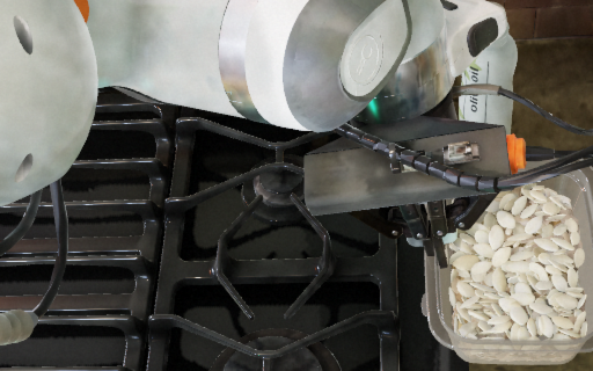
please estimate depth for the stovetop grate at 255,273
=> About 98 cm.
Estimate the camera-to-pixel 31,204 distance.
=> About 45 cm.
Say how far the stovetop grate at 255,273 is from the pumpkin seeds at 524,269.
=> About 26 cm.
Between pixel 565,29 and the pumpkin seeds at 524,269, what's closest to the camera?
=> The pumpkin seeds at 524,269.
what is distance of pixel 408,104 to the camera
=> About 68 cm.
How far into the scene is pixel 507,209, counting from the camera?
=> About 86 cm.
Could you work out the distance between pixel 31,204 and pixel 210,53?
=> About 17 cm.
